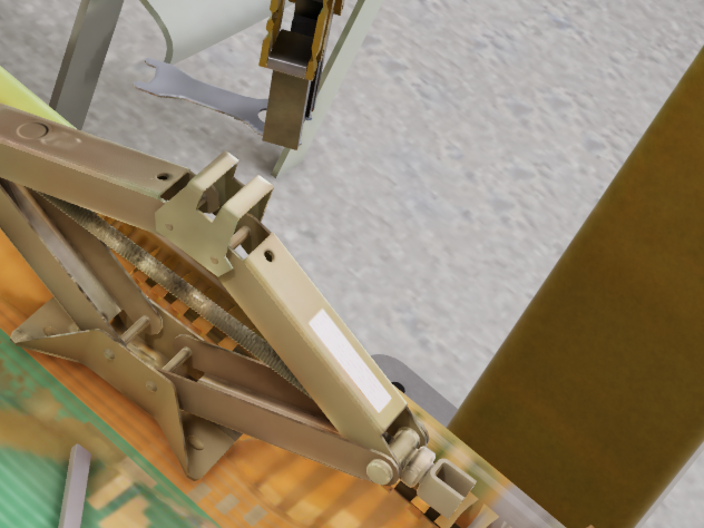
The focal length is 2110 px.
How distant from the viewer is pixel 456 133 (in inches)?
92.95

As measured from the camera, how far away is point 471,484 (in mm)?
1196

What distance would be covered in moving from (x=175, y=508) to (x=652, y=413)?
42.5 cm

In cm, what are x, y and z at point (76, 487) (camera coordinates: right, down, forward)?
(-15.4, 12.5, 117.9)

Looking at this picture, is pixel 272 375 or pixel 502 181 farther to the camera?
pixel 502 181

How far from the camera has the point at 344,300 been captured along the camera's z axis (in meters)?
2.086

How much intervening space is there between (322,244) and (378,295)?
7.9 centimetres

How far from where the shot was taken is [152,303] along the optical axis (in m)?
1.273

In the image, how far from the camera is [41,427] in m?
1.223

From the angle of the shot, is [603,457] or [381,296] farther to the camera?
[381,296]

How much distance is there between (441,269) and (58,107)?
0.666 meters

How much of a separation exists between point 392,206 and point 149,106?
276mm

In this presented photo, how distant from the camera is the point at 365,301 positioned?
2.098 m

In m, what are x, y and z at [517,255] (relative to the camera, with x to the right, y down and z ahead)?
(0.176, -0.009, 2.250)

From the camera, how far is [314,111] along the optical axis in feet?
7.019

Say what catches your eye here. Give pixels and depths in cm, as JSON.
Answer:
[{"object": "beige metal scissor jack", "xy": [316, 417], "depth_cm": 124.6}, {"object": "flat silver wrench", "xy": [172, 80], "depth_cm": 125.9}]

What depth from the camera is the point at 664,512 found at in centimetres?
205.8

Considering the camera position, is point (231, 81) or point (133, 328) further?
point (231, 81)
